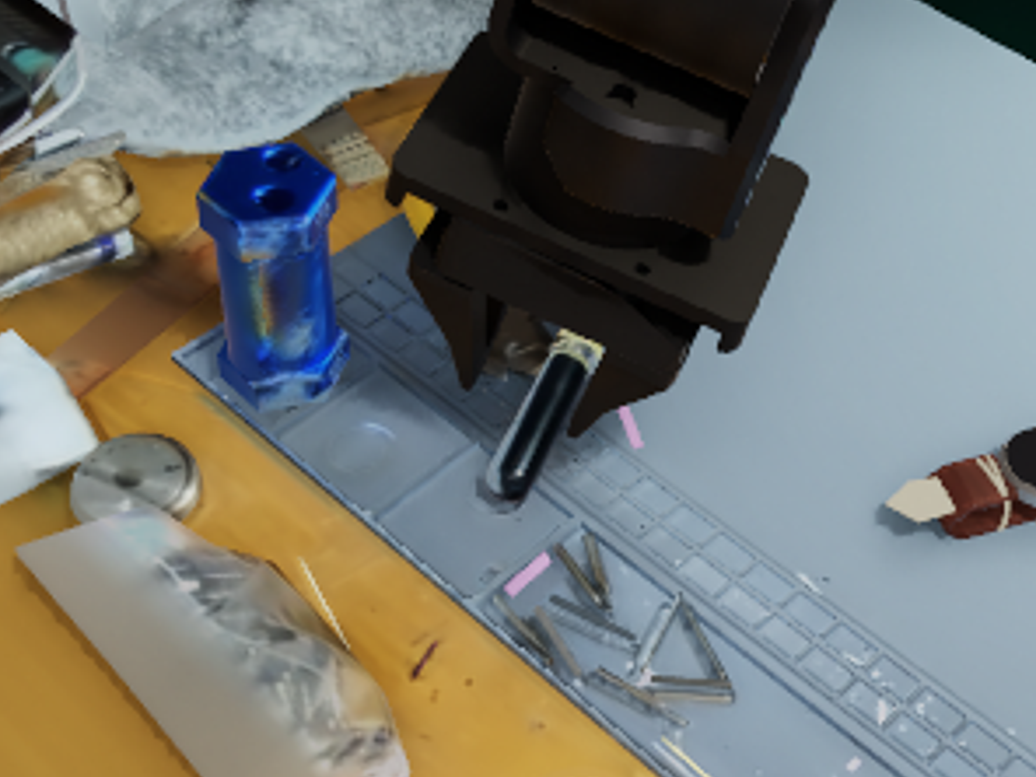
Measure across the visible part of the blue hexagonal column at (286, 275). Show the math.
True size ≈ 3.3 cm
Edge pixels: (221, 284), (332, 269)
Size in pixels = √((332 - 221)² + (284 - 269)²) = 112 px
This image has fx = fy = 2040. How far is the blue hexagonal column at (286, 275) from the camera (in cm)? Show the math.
Distance = focal length · true size / size in pixels = 2040 · 3.3 / 112 = 60.1 cm
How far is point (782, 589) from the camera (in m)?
0.587
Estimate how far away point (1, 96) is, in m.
0.675
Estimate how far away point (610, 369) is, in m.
0.543
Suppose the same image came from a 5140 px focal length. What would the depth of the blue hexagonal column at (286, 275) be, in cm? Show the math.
Distance = focal length · true size / size in pixels = 5140 · 3.3 / 112 = 151.4 cm
